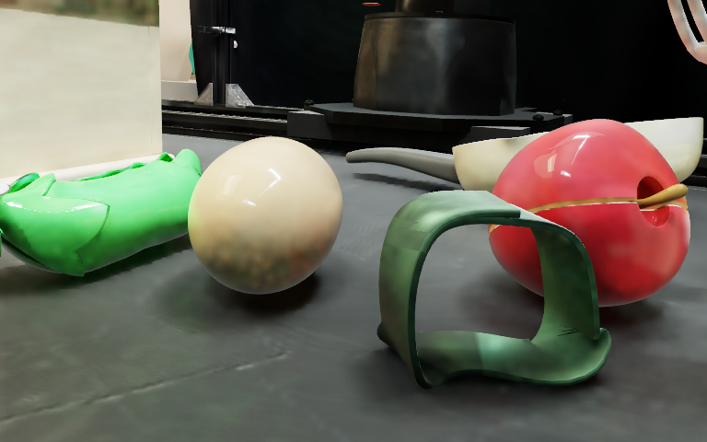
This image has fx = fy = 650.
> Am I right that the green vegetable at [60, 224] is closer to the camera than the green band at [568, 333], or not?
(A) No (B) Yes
A
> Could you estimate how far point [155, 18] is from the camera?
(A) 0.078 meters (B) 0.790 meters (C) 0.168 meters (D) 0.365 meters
D
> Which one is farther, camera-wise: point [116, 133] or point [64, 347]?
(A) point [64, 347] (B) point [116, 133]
B
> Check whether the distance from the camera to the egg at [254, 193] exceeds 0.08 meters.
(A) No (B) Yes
B
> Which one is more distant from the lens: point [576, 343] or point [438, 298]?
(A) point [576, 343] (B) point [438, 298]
B
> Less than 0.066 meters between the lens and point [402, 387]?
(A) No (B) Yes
A
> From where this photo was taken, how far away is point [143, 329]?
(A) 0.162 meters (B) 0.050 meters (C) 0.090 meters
A
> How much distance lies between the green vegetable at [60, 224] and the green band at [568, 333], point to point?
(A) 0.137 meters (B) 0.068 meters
A
